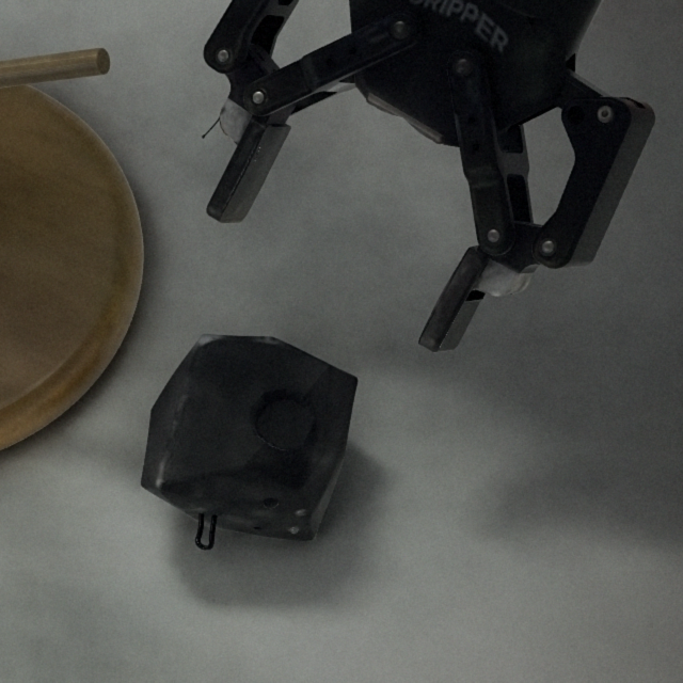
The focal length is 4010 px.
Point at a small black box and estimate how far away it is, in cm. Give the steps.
Location: (222, 421)
Opposite edges: (229, 531), (265, 336)
Size in pixels = √((265 - 229)² + (531 - 336)²) = 198 px
Physical size ≈ 6.9 cm
Distance = focal length × physical size / size in pixels = 4010 × 6.9 / 198 = 139.7 cm
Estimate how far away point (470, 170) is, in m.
1.311
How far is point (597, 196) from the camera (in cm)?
129.9
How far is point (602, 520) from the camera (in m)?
1.375
